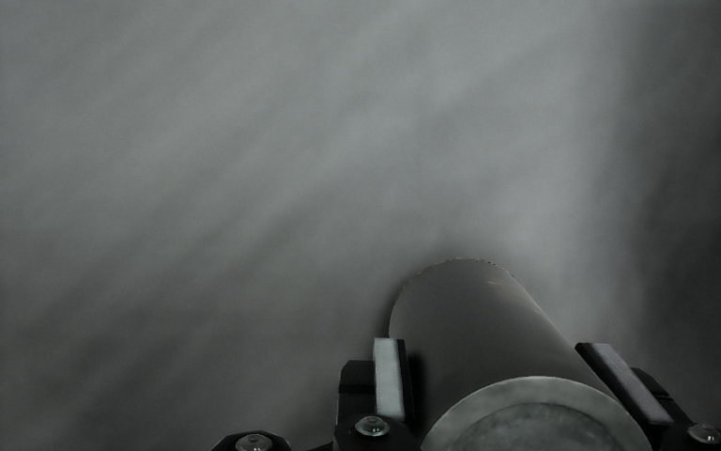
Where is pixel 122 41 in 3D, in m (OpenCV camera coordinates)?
(-0.066, -0.051, 0.209)

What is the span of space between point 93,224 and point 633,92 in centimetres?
15.8

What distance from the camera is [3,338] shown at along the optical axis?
0.720ft

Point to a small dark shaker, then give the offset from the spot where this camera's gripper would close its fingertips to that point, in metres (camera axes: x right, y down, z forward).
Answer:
[458, 318], offset (-0.008, -0.015, -0.011)

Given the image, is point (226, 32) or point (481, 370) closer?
point (481, 370)

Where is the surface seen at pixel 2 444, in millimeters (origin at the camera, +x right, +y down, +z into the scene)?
(-106, 65, 223)

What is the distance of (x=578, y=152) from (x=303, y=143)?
0.258 ft

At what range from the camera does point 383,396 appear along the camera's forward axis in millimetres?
134

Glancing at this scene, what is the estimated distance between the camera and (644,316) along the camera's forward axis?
222mm

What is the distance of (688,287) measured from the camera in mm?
221

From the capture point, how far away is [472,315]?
0.508 ft

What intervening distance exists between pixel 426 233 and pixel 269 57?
6.7 cm

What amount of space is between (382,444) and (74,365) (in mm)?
137

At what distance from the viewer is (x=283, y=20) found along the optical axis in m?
0.210

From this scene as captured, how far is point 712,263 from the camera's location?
221mm

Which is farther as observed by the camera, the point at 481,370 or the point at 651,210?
the point at 651,210

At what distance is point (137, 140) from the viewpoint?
0.213 meters
